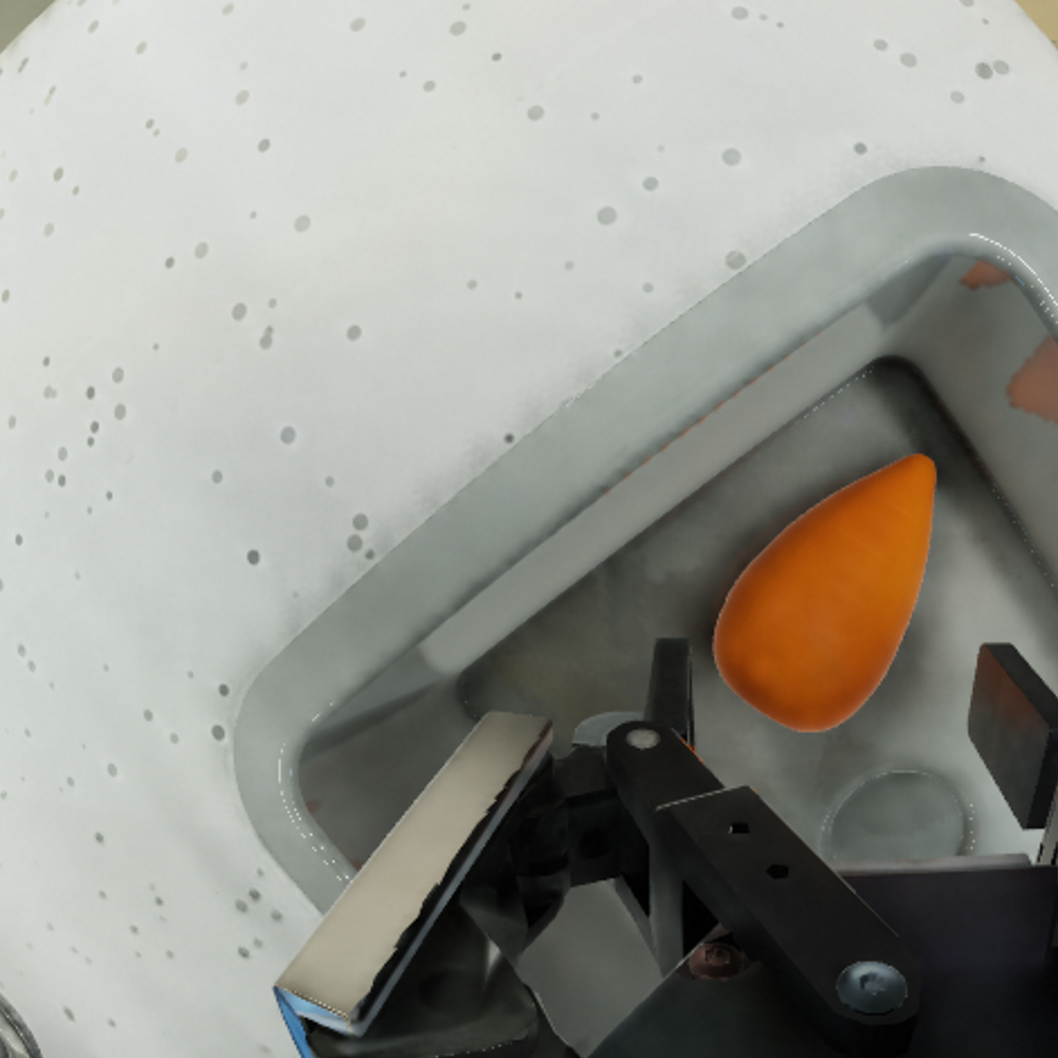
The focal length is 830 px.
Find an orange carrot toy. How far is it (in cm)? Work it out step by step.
Pixel: (870, 544)
Endpoints: (766, 716), (892, 462)
Size in pixels = √((892 − 766)² + (716 − 462)²) = 284 px
True size ≈ 6.3 cm
Depth = focal length × true size ÷ size in pixels = 830 × 6.3 ÷ 284 = 18.4 cm
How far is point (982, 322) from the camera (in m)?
0.136
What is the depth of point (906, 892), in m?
0.089
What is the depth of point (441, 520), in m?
0.133
